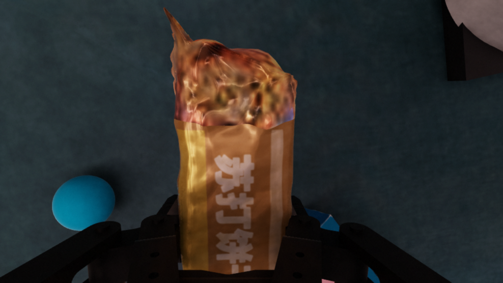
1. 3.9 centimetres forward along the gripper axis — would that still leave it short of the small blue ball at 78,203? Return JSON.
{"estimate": true}
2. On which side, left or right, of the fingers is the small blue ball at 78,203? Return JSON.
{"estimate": "left"}
